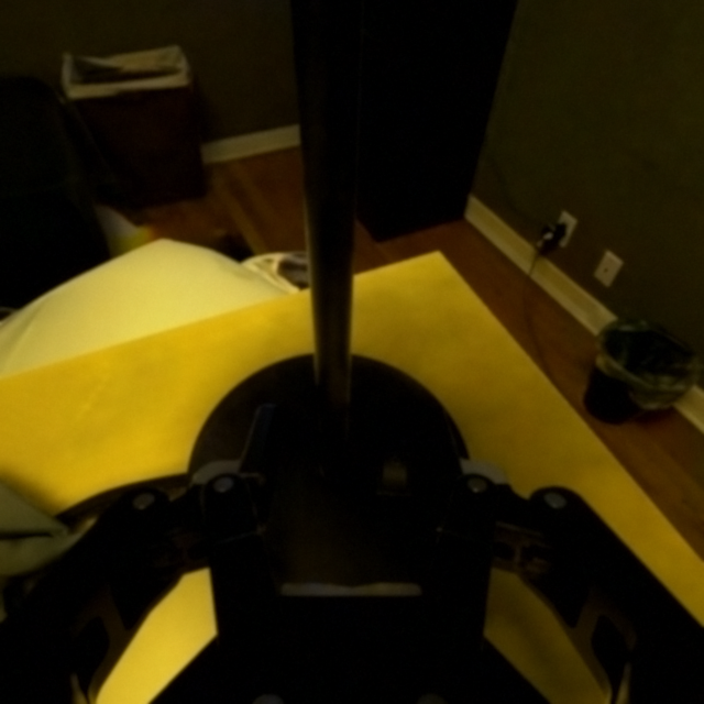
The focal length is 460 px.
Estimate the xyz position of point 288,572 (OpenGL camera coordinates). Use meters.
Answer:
(-0.023, -0.079, -0.163)

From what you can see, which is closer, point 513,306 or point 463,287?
point 463,287

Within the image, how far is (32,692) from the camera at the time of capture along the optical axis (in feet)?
0.250

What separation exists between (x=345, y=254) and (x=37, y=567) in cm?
16.9

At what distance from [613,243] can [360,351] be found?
1.620 metres

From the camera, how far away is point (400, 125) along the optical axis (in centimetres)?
161.6

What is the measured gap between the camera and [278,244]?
2.006m

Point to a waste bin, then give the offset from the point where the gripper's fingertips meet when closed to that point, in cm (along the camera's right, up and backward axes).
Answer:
(634, 348), offset (87.2, 3.8, -124.0)

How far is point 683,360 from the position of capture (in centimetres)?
131.3

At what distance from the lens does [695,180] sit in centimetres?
126.7

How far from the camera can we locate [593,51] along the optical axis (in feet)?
4.611

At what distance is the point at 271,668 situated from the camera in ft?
0.245

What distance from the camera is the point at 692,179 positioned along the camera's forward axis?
4.180ft

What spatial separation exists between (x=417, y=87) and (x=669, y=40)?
706 millimetres

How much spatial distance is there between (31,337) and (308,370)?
605mm

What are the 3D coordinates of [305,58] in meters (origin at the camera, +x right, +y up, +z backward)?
(-0.007, 0.042, -0.065)

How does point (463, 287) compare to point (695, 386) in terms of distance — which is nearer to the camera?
point (463, 287)

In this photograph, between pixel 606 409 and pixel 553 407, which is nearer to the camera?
pixel 553 407
